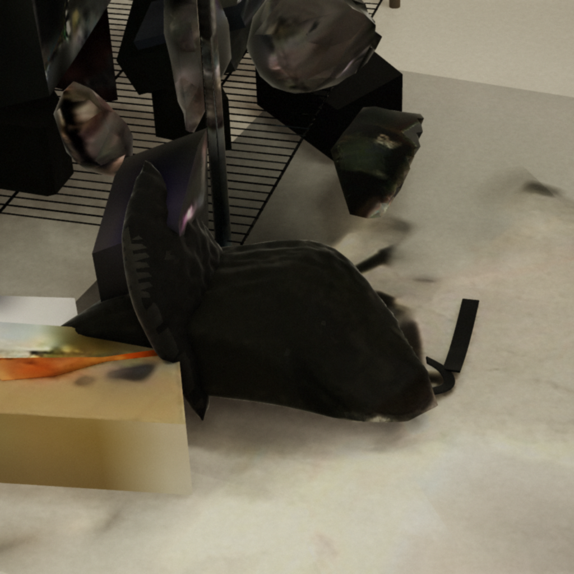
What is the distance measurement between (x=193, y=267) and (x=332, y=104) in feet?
2.313

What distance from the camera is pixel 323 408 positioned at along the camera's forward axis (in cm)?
180.7

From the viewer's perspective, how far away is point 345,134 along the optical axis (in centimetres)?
236.7

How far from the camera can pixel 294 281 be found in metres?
1.853

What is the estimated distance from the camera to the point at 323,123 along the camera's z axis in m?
2.489

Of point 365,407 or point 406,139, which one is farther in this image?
point 406,139

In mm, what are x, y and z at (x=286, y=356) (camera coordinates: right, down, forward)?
(0, 91, 1796)

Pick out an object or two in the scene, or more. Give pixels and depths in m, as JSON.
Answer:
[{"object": "rucksack", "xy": [244, 333], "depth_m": 1.799}]

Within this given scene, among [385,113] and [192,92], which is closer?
[192,92]

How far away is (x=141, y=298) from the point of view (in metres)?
1.780

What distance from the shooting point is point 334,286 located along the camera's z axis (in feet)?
6.212

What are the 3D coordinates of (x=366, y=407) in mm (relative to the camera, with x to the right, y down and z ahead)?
(105, 159, 1823)

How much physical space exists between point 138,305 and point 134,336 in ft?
0.250

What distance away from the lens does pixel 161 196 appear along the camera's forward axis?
184.3 cm

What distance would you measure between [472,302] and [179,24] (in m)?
0.616

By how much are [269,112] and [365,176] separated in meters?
0.499

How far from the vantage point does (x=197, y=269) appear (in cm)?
184.6

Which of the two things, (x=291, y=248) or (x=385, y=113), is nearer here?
(x=291, y=248)
